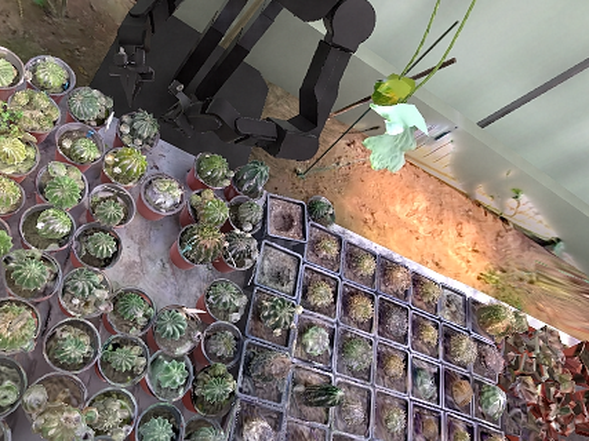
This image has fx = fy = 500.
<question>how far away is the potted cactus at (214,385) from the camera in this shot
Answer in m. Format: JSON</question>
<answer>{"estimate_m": 1.13}</answer>
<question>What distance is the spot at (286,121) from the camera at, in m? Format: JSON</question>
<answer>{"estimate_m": 1.44}</answer>
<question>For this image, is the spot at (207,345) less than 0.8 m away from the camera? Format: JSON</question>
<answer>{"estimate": false}</answer>
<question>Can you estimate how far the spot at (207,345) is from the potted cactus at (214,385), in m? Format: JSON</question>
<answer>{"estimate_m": 0.13}</answer>
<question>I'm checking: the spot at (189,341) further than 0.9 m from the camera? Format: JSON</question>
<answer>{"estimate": true}</answer>
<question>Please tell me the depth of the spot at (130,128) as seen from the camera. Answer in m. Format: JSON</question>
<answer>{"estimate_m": 1.30}</answer>
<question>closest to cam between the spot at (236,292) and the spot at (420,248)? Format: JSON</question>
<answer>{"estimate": "spot at (236,292)"}</answer>
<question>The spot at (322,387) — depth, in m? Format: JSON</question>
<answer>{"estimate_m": 1.26}</answer>
